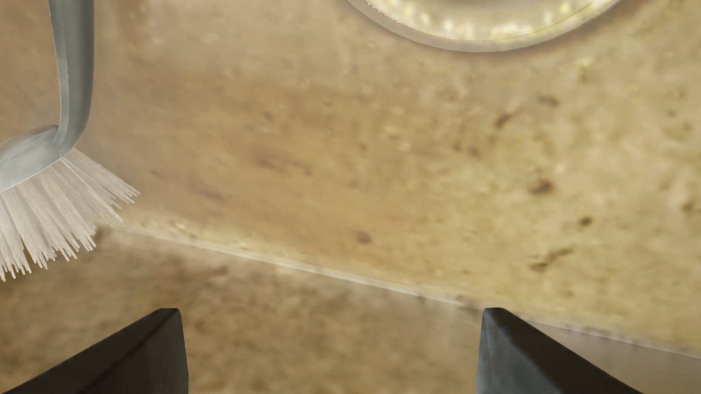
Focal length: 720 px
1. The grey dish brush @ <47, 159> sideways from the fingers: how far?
Close to 0.103 m left.
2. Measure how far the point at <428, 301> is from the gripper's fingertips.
0.180 m, roughly.
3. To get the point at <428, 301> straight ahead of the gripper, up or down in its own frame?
The gripper should go down.
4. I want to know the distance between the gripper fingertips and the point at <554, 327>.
0.187 m, roughly.
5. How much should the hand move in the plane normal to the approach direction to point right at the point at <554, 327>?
Go 0.079 m right and 0.098 m down.
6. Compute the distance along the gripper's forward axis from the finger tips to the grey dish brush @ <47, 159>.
Looks like 0.147 m.
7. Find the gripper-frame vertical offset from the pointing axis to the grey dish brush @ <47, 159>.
Move 0.034 m down.
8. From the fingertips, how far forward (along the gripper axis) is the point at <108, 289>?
The point at <108, 289> is 0.155 m ahead.
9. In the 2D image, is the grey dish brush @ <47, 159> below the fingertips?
No.
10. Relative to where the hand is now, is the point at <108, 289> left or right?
Going by the photo, left.
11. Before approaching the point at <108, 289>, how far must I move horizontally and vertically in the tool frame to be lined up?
It's 0.092 m left and 0.092 m down.
